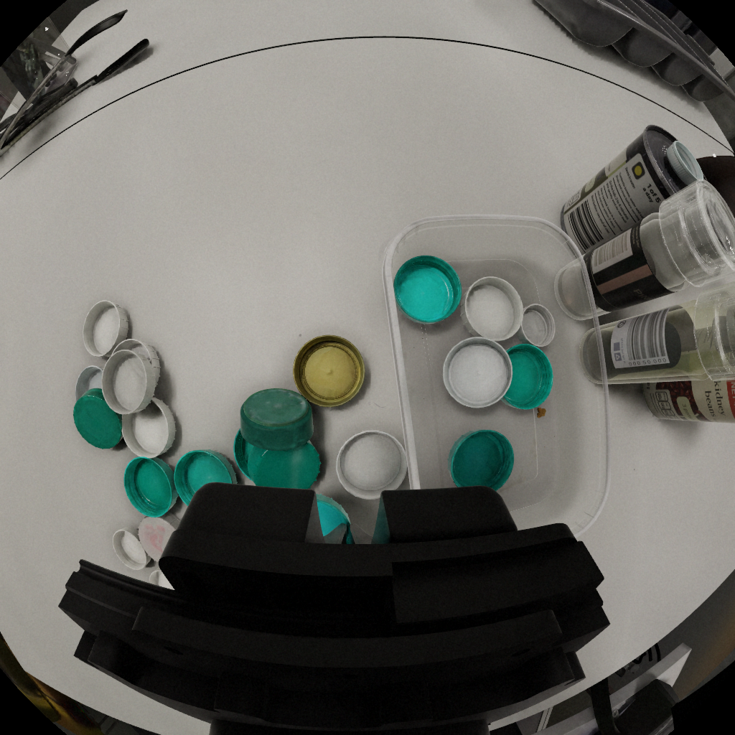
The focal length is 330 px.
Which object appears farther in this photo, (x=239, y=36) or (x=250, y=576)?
(x=239, y=36)

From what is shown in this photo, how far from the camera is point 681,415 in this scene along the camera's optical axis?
168mm

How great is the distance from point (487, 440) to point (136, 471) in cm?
23.6

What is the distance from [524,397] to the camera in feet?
0.634

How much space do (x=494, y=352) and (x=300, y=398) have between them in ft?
0.374

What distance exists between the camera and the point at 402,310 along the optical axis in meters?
0.184

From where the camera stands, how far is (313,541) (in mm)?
45

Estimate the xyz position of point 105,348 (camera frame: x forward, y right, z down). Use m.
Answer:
(0.184, -0.190, -0.014)

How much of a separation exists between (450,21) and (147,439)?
0.531m

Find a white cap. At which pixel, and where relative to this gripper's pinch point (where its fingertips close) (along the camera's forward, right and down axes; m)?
(379, 452), offset (0.043, 0.017, -0.029)

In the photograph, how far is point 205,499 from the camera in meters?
0.043

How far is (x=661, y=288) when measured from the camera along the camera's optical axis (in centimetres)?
11.6

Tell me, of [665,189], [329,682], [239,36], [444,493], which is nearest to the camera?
[329,682]

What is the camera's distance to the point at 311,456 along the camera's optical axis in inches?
6.79

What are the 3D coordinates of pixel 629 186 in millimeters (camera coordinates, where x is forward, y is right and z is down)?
(128, 154, -107)

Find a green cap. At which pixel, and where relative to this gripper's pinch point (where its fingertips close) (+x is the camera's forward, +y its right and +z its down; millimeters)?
(431, 297), offset (48, 49, -122)

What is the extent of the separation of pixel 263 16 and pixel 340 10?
3.76 inches

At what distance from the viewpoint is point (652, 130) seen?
0.357ft

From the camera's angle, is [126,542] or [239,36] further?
[239,36]

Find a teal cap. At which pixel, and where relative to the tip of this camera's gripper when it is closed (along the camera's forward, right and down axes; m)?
(485, 467), offset (0.043, 0.084, -0.017)

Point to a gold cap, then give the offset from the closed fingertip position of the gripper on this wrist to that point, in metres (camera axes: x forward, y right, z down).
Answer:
[337,366], offset (0.045, -0.008, -0.080)
